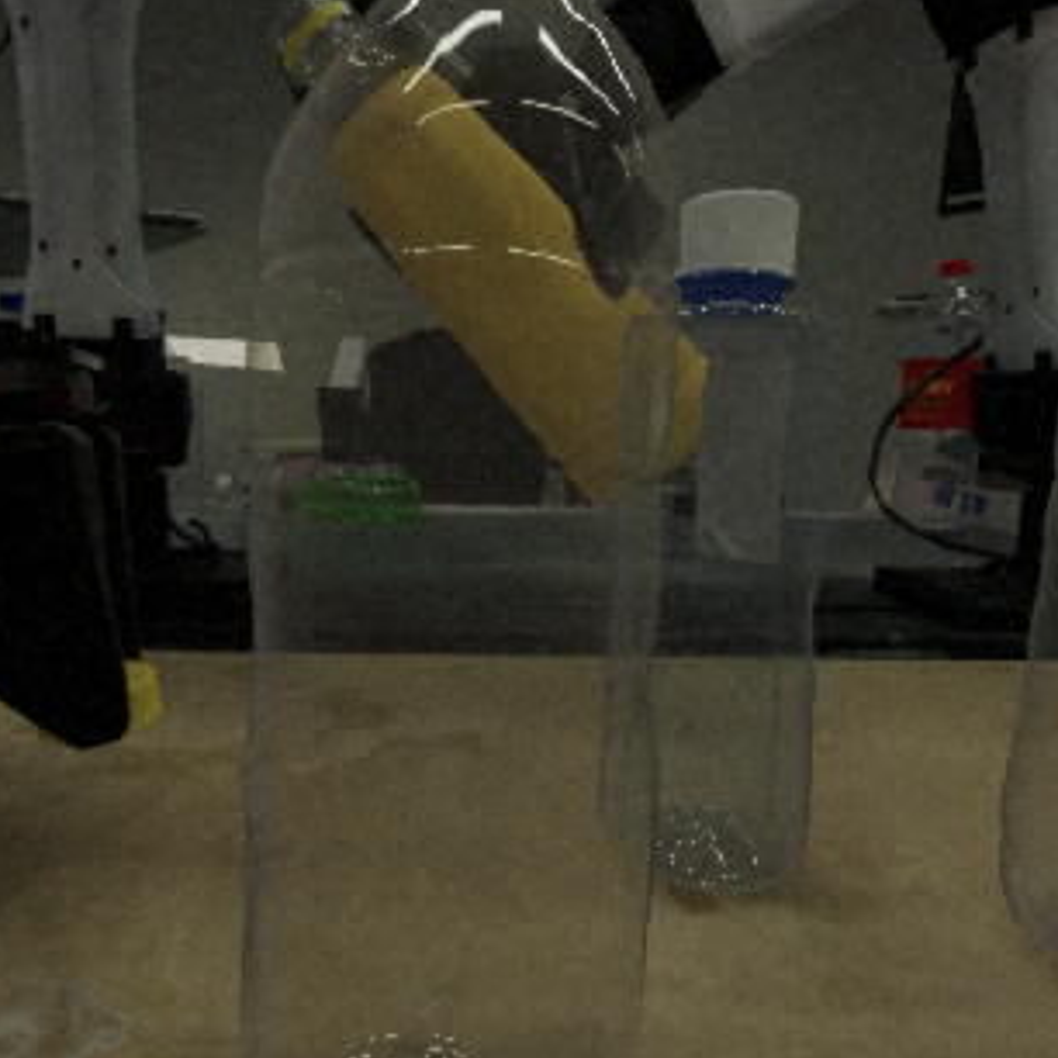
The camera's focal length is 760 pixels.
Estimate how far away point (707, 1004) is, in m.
0.17
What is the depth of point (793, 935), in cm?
19.0
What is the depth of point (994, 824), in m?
0.24
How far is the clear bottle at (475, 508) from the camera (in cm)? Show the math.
Actual size ~ 5.0 cm
Opposite edges: (249, 506), (659, 510)
Size in the image = sqrt((659 - 249)**2 + (510 - 506)**2) = 410 px
Depth = focal length * actual size / size in the image = 760 * 5.0 / 410 = 9.3 cm
